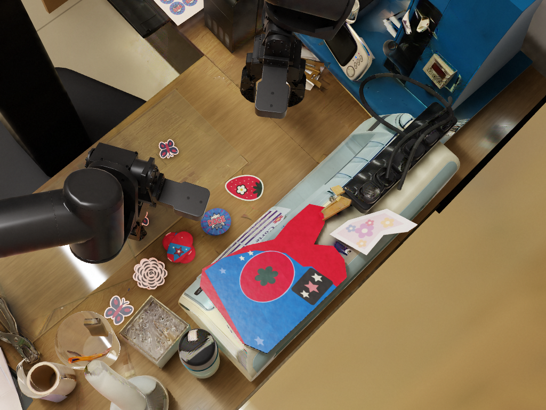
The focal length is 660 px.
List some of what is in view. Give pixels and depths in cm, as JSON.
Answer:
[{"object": "white paper roll", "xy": [40, 373], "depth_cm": 105.6}, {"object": "flower print paper cutout", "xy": [354, 230], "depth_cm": 103.9}]

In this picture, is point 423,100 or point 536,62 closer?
point 423,100

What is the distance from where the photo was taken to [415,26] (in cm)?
113.8

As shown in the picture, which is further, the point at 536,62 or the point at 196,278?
the point at 536,62

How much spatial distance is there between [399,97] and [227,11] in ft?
1.205

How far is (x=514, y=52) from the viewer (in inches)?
49.63

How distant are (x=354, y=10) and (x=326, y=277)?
0.528 m

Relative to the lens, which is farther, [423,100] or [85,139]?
[85,139]

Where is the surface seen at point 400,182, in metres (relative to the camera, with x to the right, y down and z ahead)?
(0.201, -0.035, 1.033)

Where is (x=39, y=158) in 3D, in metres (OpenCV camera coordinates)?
(-0.583, -0.117, 1.637)

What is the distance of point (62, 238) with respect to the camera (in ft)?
2.784

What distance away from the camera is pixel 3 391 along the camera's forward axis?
109.2 centimetres

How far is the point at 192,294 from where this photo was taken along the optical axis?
107.6 centimetres

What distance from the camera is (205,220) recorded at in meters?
1.208

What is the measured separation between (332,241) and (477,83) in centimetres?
43.8

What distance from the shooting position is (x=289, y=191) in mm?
1196

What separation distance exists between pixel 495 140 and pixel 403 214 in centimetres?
34.5

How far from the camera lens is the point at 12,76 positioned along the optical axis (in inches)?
51.78
